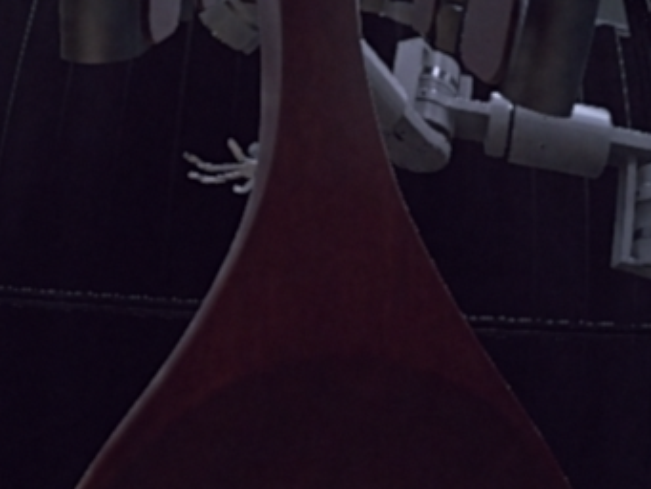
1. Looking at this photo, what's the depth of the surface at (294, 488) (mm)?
61
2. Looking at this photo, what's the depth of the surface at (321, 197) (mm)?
62
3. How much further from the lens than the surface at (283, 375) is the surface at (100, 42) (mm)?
69
